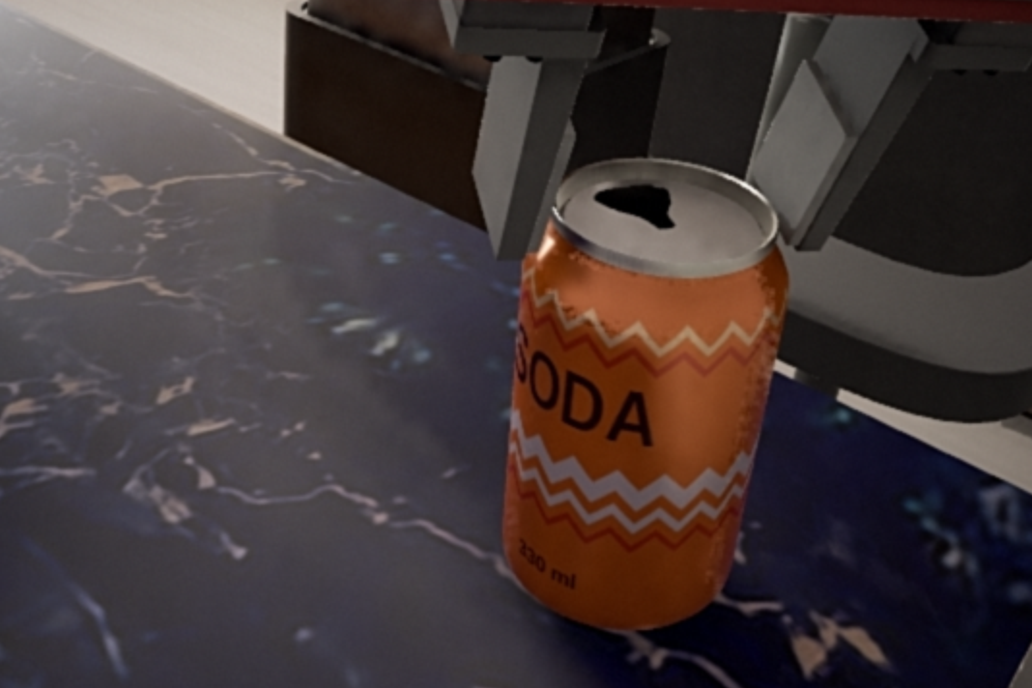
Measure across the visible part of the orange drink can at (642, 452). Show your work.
Actual span ≈ 12.3 cm
Opposite edges: (629, 630), (664, 160)
Span in the image = √((664 − 629)² + (630 − 160)²) = 471 px
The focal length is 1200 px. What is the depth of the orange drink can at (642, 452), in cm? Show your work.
Depth = focal length × actual span ÷ span in the image = 1200 × 12.3 ÷ 471 = 31.3 cm
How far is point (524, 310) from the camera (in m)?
0.292
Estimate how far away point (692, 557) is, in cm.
30.8
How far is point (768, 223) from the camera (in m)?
0.292
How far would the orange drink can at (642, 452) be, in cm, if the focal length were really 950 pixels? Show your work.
Depth = focal length × actual span ÷ span in the image = 950 × 12.3 ÷ 471 = 24.8 cm
